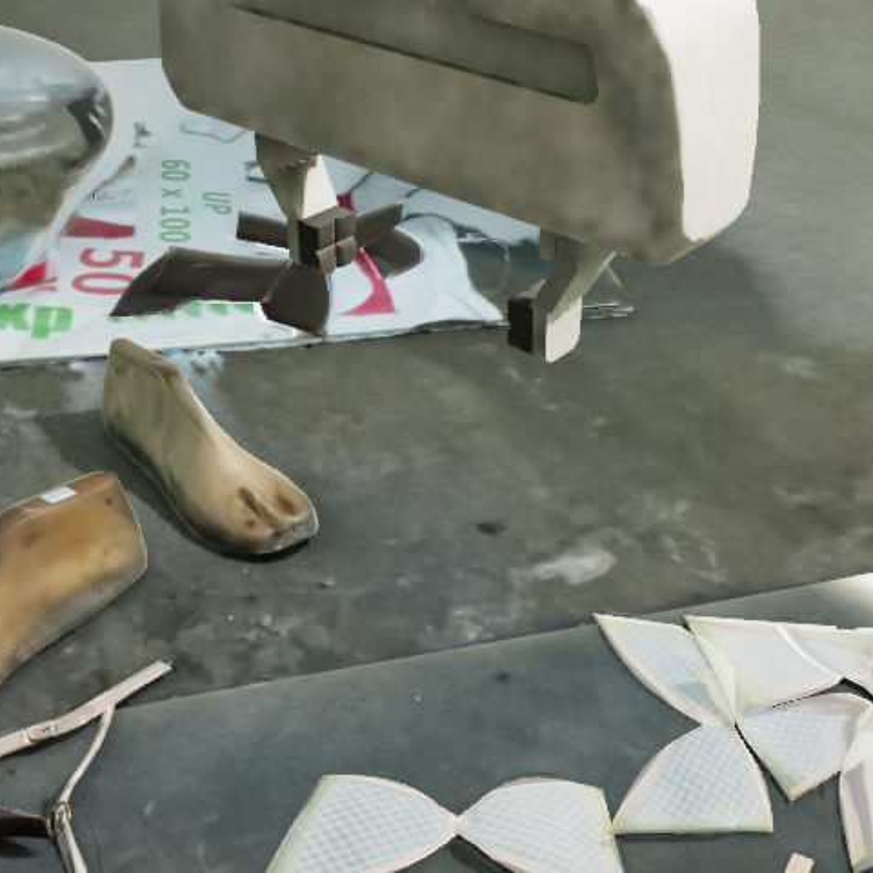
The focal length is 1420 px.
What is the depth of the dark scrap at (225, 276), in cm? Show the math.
Actual size ≈ 12.5 cm
Opposite edges: (158, 269), (278, 283)
Size in pixels = √((278 - 158)² + (283 - 269)²) = 121 px
Depth = focal length × actual size / size in pixels = 1420 × 12.5 / 121 = 146.7 cm
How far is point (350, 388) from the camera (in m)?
1.287
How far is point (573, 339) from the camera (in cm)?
42.8
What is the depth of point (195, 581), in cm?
105.2
